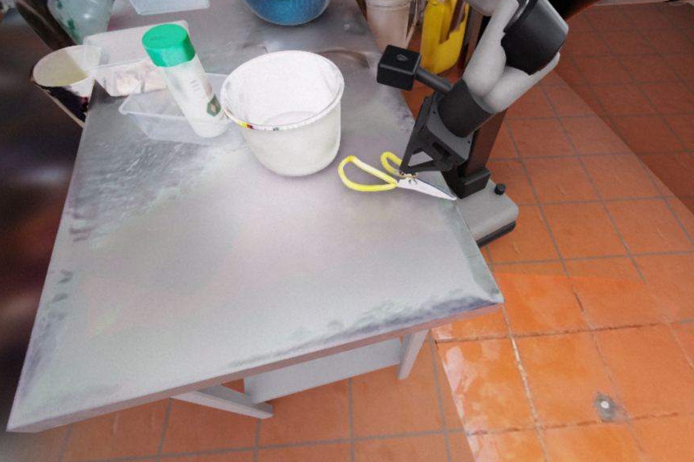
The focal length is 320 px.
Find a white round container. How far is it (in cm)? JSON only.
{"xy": [271, 80], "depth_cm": 53.6}
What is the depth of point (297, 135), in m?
0.456
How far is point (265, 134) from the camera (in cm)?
45.0
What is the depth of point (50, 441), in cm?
101.6
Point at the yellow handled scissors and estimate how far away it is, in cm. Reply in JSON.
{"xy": [430, 190], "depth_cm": 48.6}
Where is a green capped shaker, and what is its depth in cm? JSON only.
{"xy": [188, 80], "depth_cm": 48.7}
